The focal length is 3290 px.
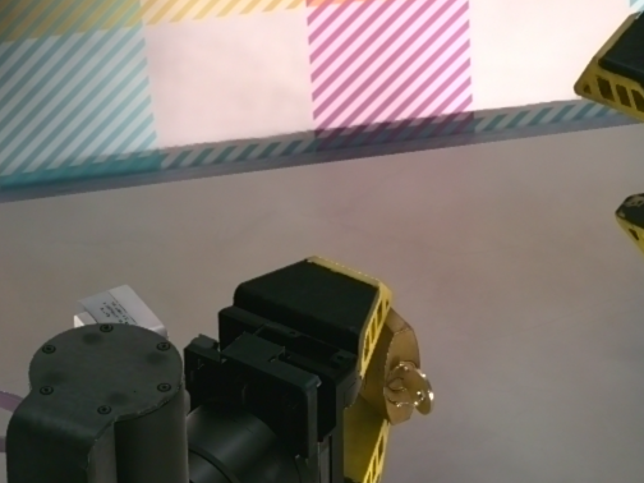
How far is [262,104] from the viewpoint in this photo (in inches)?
70.60

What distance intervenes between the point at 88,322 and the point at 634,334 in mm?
418

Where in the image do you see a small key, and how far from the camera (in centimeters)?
(413, 385), 133.2 centimeters

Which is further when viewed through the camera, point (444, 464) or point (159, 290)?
point (159, 290)

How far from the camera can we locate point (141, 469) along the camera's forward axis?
46.44 inches

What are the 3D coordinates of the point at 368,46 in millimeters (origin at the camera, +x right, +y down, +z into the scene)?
(25, -105, 1779)

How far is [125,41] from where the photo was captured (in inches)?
69.16

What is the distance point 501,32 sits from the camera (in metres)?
1.784

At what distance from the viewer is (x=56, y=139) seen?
5.874ft

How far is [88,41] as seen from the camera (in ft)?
5.753

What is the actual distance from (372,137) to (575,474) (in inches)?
11.99

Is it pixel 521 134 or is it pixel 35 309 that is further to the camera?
pixel 521 134

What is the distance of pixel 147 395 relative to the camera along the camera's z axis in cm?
117.2

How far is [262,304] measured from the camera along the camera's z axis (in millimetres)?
1300

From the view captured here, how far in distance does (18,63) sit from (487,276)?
278 millimetres

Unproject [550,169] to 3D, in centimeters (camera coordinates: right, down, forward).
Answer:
(12.2, -3.9, 176.2)

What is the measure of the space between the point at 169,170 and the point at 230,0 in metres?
0.115

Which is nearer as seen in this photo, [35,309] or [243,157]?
[35,309]
